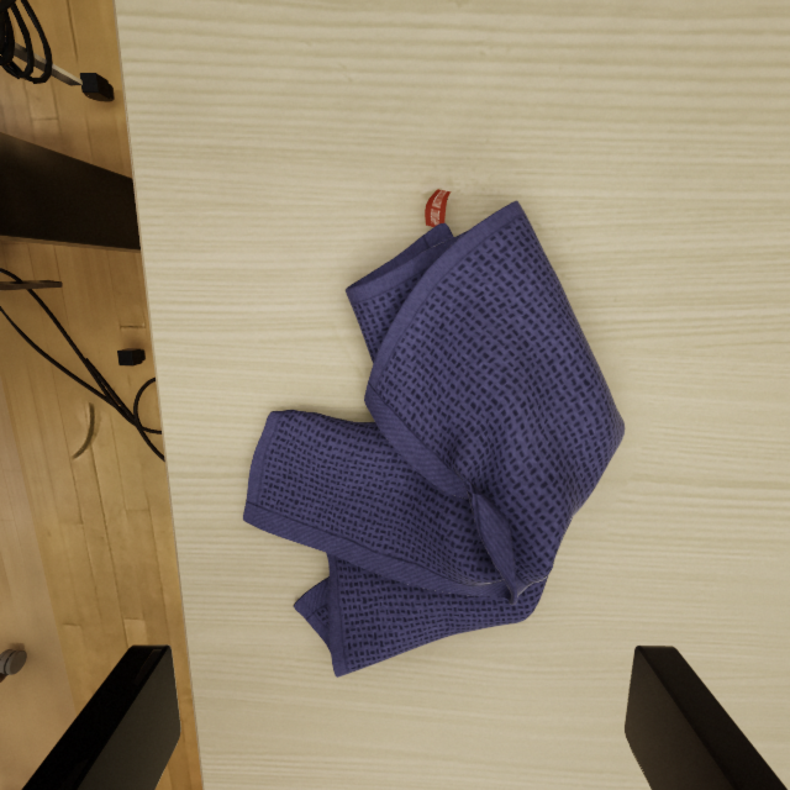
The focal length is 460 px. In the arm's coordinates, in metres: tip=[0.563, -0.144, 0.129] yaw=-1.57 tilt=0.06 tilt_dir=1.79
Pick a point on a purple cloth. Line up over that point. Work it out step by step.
Purple cloth: at (457, 500)
Spot straight below the gripper: (413, 433)
Offset right in the image ≈ 0.023 m
Offset up in the image ≈ -0.032 m
Image right, in the arm's axes = (cos(yaw), sin(yaw)) = (cos(-1.57), sin(-1.57)) = (0.001, -1.000)
Image up, in the arm's axes = (-sin(yaw), cos(yaw)) = (1.000, 0.001)
Move = offset right × image right + offset up × image up = 0.023 × (0.001, -1.000) + (-0.032) × (1.000, 0.001) = (-0.032, -0.023) m
Target = tip + move = (0.563, -0.144) + (-0.032, -0.023) = (0.531, -0.167) m
Distance to move = √((-0.032)² + (-0.023)²) = 0.039 m
Lined up to begin with (within 0.02 m)? 0.039 ≥ 0.02, so no
